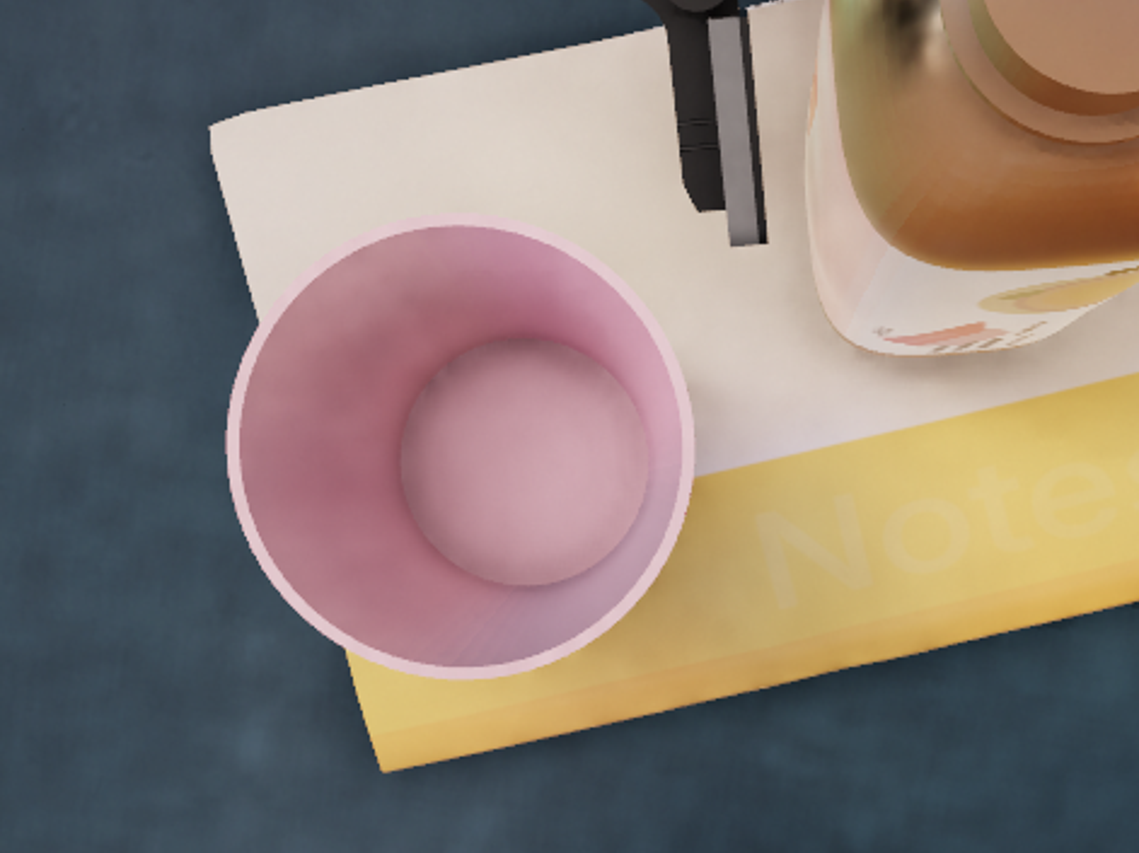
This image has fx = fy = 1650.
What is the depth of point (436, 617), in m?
0.31
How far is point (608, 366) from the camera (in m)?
0.35
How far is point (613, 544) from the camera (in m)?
0.36
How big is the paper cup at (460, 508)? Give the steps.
True size ≈ 7.6 cm
Opposite edges: (460, 212), (460, 679)
Apparent size = 679 − 212 = 467 px
